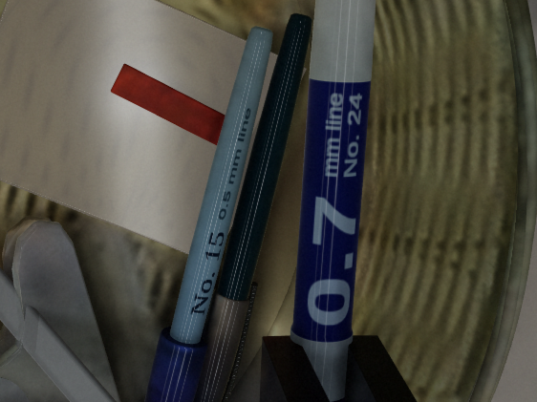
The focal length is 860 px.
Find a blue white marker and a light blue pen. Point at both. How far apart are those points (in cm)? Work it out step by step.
Blue white marker: at (341, 77), depth ≈ 14.6 cm
Light blue pen: at (162, 389), depth ≈ 23.3 cm
Offset across the image ≈ 7.6 cm
Depth offset = 23.3 - 14.6 = 8.7 cm
Distance = √(offset across the image² + depth offset²) = √(7.6² + 8.7²) = 11.6 cm
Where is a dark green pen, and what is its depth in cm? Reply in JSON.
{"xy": [255, 216], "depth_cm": 22.3}
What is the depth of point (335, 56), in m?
0.15
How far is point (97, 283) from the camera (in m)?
0.24
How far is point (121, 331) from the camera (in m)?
0.24
